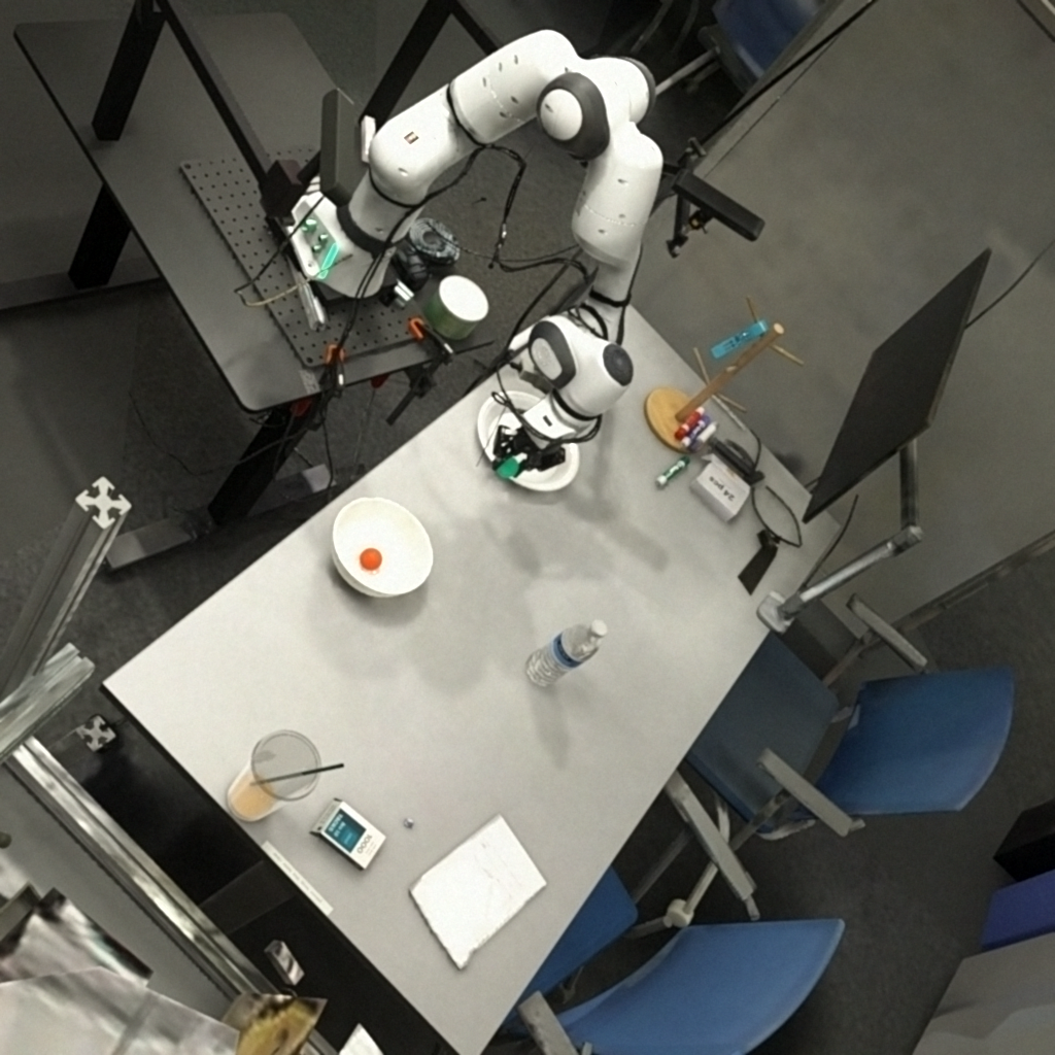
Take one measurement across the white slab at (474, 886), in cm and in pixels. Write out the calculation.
True size ~ 13.6 cm
Opposite edges: (448, 854), (504, 923)
Size in the image = sqrt((504 - 448)**2 + (923 - 854)**2) = 89 px
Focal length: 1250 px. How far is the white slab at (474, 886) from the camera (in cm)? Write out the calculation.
Distance from the camera = focal length * true size / size in the image = 1250 * 13.6 / 89 = 191.0 cm
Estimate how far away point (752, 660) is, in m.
2.909
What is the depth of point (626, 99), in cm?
180.4
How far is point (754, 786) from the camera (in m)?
2.727
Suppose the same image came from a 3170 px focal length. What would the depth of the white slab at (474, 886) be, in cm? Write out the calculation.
Distance from the camera = focal length * true size / size in the image = 3170 * 13.6 / 89 = 484.4 cm
